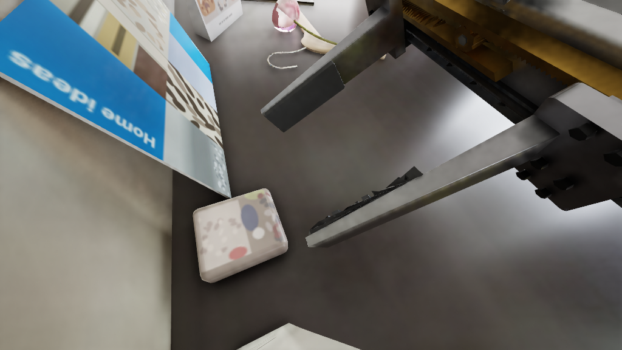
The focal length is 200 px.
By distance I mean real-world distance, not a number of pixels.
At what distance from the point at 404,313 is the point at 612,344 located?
153 millimetres

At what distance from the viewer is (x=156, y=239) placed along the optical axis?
139mm

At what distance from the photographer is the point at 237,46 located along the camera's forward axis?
340 millimetres

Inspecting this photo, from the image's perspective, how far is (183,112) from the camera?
167 millimetres

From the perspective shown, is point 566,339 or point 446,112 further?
point 446,112

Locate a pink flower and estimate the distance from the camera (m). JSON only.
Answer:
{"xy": [288, 17], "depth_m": 0.357}

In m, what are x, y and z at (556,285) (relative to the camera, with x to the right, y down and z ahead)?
(0.202, 0.091, 0.163)

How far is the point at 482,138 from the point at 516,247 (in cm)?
14.3

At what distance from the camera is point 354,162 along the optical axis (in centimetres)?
21.8

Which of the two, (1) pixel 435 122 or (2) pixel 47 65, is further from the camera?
(1) pixel 435 122

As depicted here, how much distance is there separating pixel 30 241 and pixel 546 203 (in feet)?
1.22

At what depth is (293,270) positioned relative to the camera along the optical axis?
0.15 meters

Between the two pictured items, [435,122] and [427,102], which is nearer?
[435,122]

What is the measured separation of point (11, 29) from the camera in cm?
7.5

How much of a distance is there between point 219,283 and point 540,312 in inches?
9.55

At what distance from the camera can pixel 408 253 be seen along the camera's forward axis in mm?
167

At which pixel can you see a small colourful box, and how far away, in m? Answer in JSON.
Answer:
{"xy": [228, 236], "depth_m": 0.142}

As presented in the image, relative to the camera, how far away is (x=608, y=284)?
0.549 feet

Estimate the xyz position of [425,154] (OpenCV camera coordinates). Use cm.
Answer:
(13.6, -2.5, 23.5)
